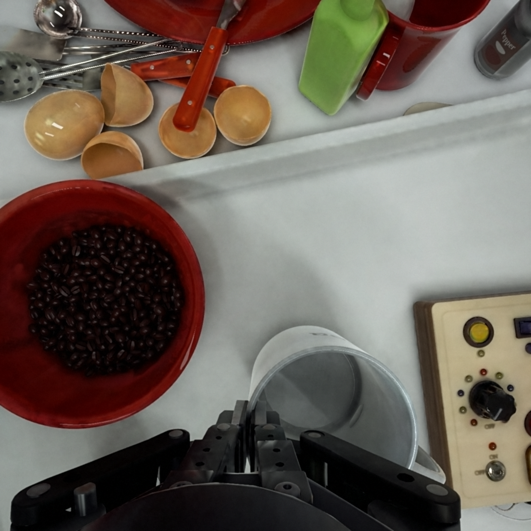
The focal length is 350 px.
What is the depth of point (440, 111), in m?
0.28
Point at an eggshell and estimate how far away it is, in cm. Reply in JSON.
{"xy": [120, 109], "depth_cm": 26.7}
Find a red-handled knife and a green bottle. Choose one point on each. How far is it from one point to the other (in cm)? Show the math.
Red-handled knife: at (193, 110), depth ~ 26.1 cm
Green bottle: at (341, 62), depth ~ 24.2 cm
Gap in the image plane ~ 10.8 cm
Depth gap = 26.1 - 24.2 = 1.9 cm
Total distance = sqrt(gap in the image plane**2 + depth gap**2) = sqrt(10.8**2 + 1.9**2) = 11.0 cm
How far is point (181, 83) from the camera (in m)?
0.30
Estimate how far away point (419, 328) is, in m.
0.29
